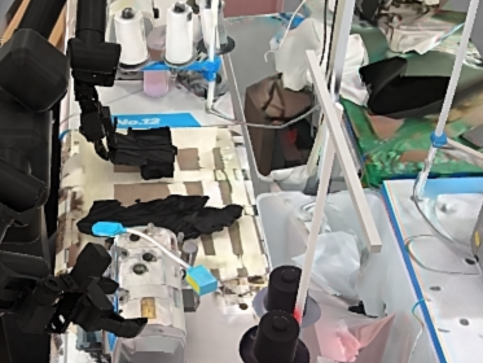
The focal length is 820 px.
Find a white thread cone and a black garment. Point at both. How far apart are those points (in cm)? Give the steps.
White thread cone: pixel (126, 17), depth ≈ 228.2 cm
Black garment: pixel (152, 141), depth ≈ 232.6 cm
Gap across the image ≈ 34.9 cm
Depth gap = 232.6 − 228.2 = 4.4 cm
Straight-line distance = √(gap across the image² + depth gap²) = √(34.9² + 4.4²) = 35.2 cm
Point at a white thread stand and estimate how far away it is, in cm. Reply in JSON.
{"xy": [211, 65], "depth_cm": 240.6}
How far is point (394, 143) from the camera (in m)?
2.412
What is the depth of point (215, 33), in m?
2.345
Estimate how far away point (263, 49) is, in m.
3.121
